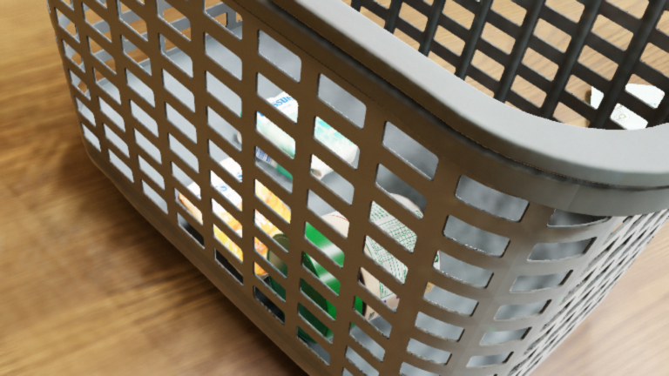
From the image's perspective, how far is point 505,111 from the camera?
26.6cm

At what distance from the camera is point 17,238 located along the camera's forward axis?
1.852ft

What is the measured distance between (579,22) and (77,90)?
1.056 feet

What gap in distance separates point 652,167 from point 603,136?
0.70 inches

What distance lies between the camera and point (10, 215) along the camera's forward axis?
0.577m

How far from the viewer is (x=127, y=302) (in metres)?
0.539

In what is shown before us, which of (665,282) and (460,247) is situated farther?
(665,282)

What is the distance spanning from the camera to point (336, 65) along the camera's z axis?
29.4 cm

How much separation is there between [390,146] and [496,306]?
0.297 meters

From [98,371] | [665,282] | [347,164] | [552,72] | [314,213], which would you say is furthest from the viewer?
[552,72]

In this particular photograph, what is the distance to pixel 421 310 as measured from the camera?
36.9 cm

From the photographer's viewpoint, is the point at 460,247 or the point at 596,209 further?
the point at 460,247

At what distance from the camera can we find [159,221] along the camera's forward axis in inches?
21.47

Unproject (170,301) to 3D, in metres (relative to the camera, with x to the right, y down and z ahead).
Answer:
(-0.106, 0.073, 0.544)

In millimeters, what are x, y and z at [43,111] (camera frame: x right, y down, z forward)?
(-225, -59, 655)

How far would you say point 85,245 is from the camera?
1.863ft

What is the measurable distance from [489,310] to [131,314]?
0.265 m
